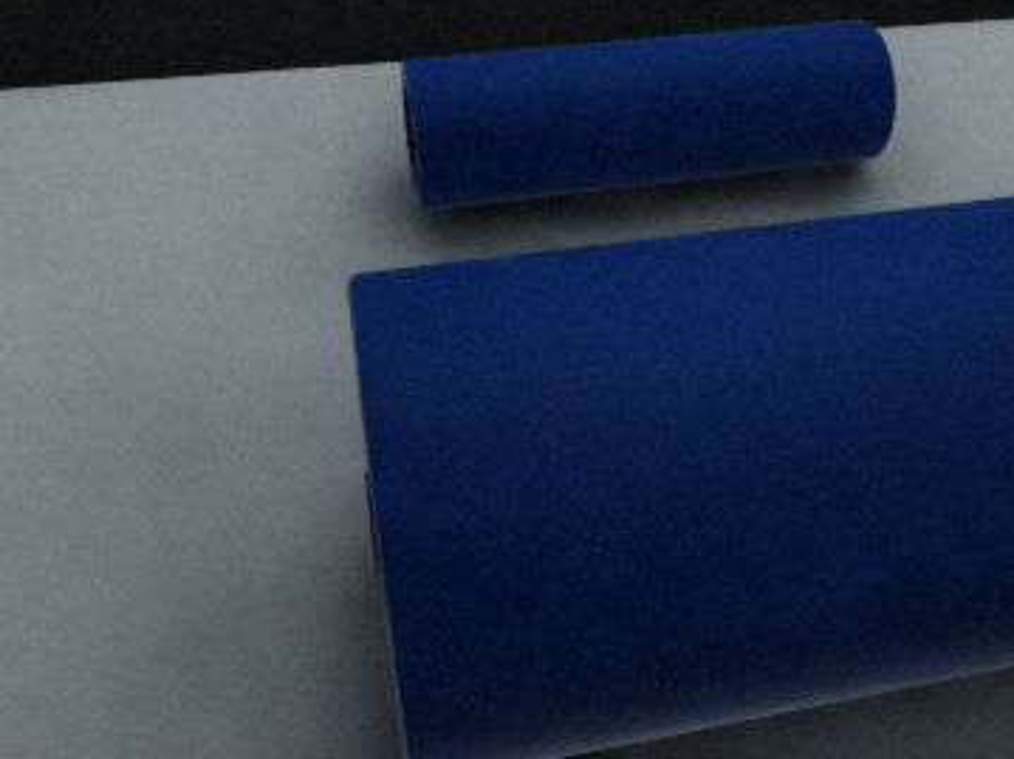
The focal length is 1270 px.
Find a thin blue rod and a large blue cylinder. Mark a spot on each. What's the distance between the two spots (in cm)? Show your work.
Thin blue rod: at (769, 111), depth ≈ 12.8 cm
Large blue cylinder: at (721, 531), depth ≈ 7.3 cm
Difference across the image ≈ 3.2 cm
Depth difference = 12.8 − 7.3 = 5.5 cm
Total distance = √(difference across the image² + depth difference²) = √(3.2² + 5.5²) = 6.4 cm
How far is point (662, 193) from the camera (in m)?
0.14
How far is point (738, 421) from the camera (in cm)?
7.4
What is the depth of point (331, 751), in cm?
9.1
